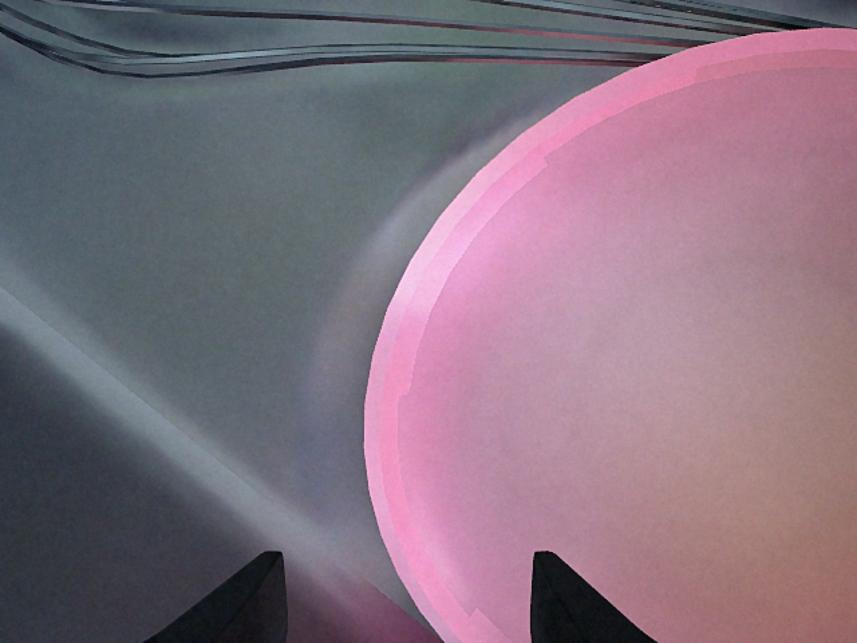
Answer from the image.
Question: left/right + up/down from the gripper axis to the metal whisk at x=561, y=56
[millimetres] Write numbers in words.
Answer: Thirty-three millimetres right, seventy-two millimetres up.

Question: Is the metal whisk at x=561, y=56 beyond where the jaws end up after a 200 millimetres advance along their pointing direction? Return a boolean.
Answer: False

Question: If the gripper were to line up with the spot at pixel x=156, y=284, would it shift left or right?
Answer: Left.

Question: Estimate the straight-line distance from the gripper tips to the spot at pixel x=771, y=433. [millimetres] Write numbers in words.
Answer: One hundred forty-three millimetres.

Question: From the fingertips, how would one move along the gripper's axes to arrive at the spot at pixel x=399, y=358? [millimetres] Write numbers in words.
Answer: Four millimetres left, one millimetre up, eighty-two millimetres forward.

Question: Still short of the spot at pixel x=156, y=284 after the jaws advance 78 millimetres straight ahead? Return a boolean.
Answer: True

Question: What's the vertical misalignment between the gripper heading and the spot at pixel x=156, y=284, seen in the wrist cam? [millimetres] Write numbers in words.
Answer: Six millimetres up.

